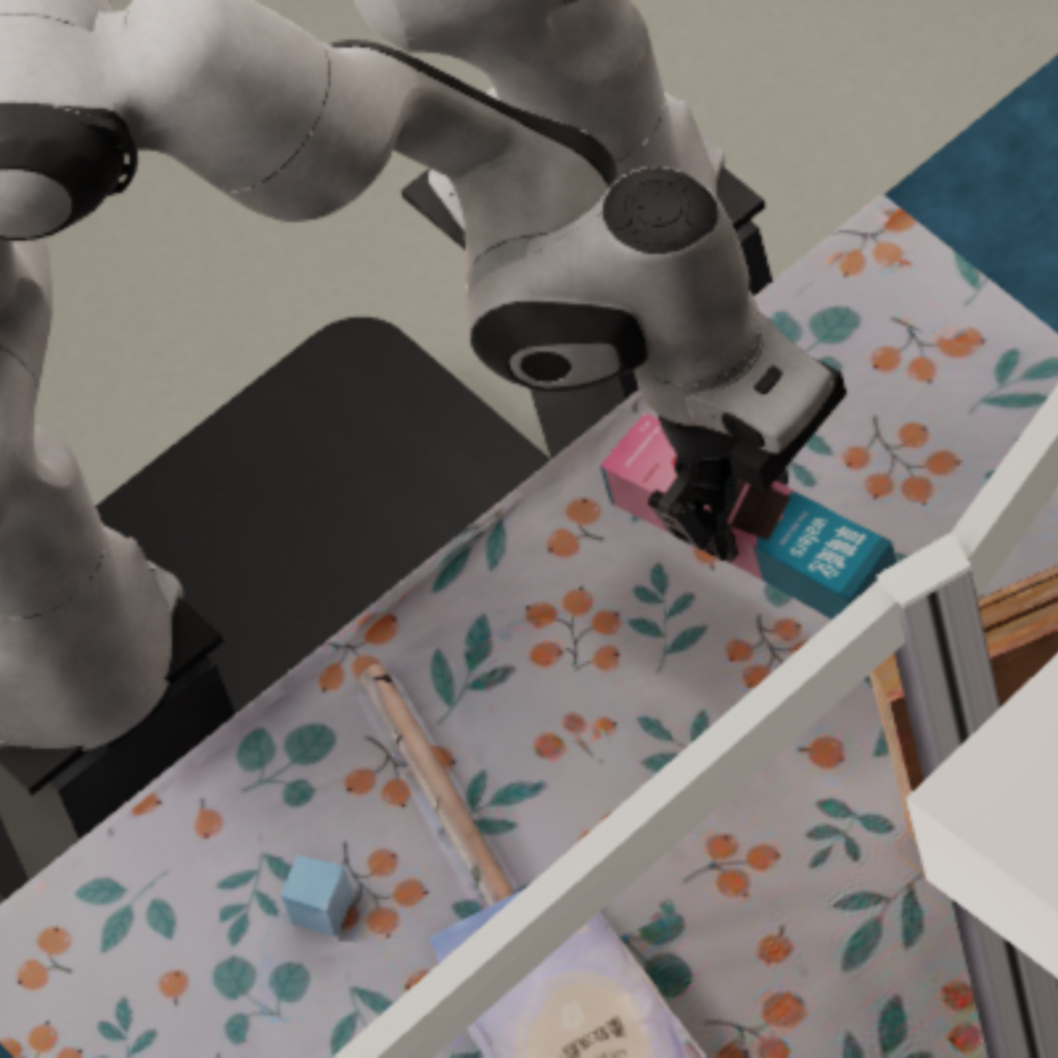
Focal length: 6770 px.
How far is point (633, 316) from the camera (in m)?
4.253
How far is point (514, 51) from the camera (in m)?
4.503
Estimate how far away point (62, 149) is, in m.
4.014
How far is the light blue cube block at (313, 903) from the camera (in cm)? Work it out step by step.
Actual size ≈ 4.8 cm
Endpoints: (306, 928), (327, 862)
Size in pixels = √((327 - 306)² + (928 - 862)²) = 69 px
Depth = focal length × actual size / size in pixels = 6770 × 4.8 / 69 = 471.0 cm
